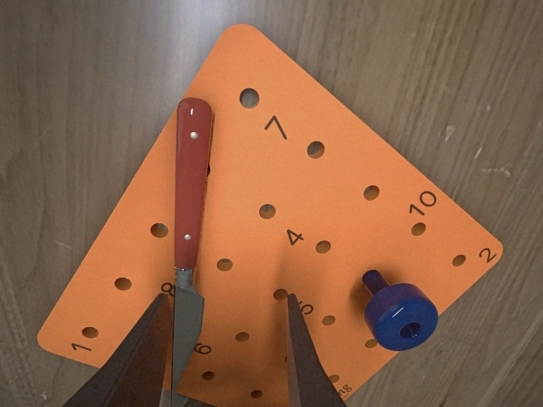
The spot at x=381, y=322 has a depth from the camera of 0.139 meters.
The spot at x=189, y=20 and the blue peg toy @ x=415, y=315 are 0.166 meters apart.
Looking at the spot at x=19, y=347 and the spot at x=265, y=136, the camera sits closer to the spot at x=265, y=136.
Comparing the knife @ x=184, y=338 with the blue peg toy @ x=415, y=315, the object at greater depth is the knife.
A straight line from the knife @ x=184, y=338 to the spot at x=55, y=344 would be 0.072 meters long.
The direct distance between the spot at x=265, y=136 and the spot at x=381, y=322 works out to 0.104 meters.
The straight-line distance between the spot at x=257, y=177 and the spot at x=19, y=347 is 0.183 meters.
